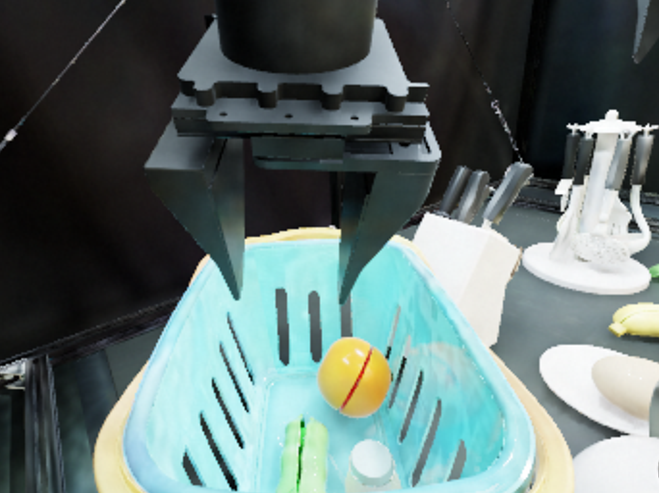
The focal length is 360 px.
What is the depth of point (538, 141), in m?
0.890
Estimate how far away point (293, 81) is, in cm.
11.5
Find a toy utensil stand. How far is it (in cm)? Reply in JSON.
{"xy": [621, 276], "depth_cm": 46.0}
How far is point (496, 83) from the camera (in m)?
0.800
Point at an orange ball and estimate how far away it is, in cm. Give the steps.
Location: (343, 353)
Opposite edges: (324, 400), (355, 337)
Apparent span = √((355 - 324)² + (400 - 337)²) = 70 px
Real span ≈ 5.6 cm
Distance = focal length · real span / apparent span = 360 · 5.6 / 70 = 28.8 cm
